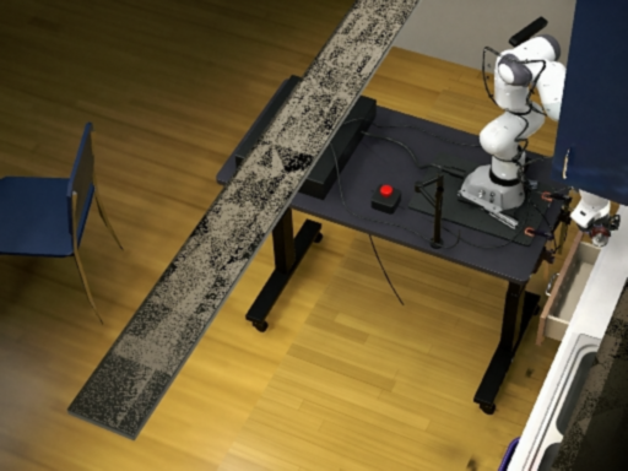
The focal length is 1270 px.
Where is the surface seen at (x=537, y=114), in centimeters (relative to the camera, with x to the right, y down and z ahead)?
(74.7, -40.3, 424.8)

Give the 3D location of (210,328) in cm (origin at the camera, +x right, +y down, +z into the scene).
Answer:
(-43.4, 38.8, 532.7)

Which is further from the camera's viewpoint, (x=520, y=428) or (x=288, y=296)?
(x=288, y=296)

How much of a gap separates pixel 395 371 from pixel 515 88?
150.1 cm

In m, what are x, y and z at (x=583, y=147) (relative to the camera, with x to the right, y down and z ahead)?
(0.786, -0.256, 3.713)

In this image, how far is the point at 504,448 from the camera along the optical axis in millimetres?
4894

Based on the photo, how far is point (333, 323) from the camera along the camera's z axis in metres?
5.32

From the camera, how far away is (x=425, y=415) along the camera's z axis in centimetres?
500.5

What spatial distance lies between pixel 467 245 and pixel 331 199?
52.4cm

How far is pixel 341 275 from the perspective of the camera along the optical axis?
5491mm

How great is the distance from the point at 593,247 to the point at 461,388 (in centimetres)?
89.4

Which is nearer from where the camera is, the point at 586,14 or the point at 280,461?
the point at 586,14

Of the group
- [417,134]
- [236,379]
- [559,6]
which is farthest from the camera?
[559,6]

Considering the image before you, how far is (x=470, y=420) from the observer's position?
498.3 cm

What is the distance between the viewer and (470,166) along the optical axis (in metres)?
4.66

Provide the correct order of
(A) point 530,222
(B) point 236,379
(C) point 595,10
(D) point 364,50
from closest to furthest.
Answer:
(D) point 364,50 → (C) point 595,10 → (A) point 530,222 → (B) point 236,379

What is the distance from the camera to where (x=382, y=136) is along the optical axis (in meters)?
4.75

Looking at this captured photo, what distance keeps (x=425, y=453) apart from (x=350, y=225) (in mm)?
1000

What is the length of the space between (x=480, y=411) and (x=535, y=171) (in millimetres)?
1006

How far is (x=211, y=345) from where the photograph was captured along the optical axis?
526.7 cm

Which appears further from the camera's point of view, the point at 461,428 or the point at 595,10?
the point at 461,428

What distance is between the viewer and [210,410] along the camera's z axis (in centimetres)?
505.6

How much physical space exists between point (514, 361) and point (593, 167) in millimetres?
1583
